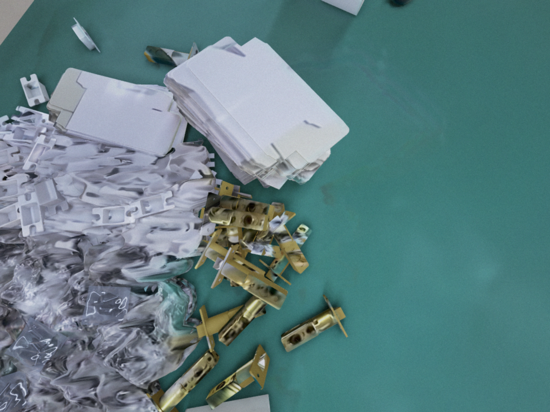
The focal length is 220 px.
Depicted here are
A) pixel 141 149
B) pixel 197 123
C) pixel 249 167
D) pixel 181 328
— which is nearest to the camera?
pixel 249 167

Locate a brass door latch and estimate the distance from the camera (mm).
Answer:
(277, 296), 256 mm

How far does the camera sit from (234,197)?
0.304 m

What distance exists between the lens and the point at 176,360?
0.922 feet

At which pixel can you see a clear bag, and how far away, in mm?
(168, 301), 284 mm

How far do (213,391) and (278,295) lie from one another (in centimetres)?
17.4

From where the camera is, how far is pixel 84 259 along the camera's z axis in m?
0.311

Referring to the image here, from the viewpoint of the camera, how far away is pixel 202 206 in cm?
34.6

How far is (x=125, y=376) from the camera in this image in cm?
26.7

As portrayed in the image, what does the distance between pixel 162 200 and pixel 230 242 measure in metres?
0.114

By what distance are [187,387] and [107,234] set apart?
0.234m

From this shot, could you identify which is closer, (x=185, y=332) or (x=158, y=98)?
(x=185, y=332)

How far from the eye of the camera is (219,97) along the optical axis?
0.268m

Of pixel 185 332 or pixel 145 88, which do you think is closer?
pixel 185 332

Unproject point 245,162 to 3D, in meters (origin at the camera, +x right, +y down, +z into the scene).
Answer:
(-0.035, -0.051, 0.259)

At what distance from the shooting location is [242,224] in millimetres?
268

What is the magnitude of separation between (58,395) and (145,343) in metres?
0.117

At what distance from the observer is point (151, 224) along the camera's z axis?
303 mm

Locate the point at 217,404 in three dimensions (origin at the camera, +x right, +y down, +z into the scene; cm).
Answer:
(-7.4, 25.5, 28.3)
